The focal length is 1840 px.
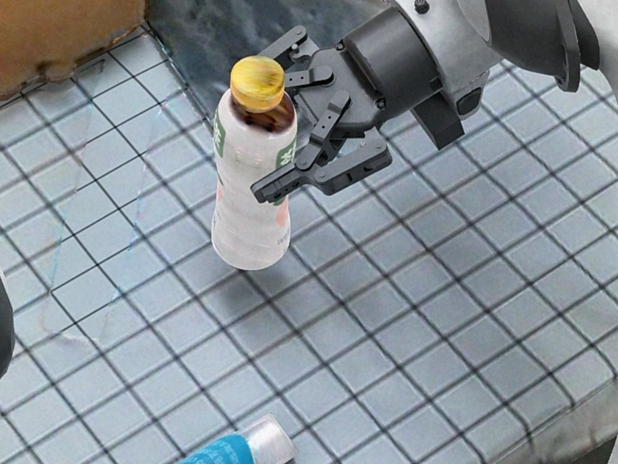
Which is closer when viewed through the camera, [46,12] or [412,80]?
[412,80]

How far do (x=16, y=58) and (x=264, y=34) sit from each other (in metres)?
0.23

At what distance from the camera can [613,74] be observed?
92.2 cm

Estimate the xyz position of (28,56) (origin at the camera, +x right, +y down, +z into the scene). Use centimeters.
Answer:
(-24.4, -15.3, 160.7)

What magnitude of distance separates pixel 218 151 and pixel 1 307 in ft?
2.03

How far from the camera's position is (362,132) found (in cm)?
140.7

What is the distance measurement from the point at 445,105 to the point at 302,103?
0.395 feet

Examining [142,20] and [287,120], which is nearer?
[287,120]

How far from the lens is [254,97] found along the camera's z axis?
52.58 inches

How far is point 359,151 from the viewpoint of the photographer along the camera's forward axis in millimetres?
1382

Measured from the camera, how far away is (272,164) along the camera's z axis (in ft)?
4.55

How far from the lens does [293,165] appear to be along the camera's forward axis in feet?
4.56

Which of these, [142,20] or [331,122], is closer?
[331,122]

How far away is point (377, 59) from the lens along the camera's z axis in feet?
4.54

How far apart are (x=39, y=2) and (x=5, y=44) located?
0.05m

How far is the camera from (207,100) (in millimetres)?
1640

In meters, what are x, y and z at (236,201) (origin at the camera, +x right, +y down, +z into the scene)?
(-0.056, -0.023, 1.430)
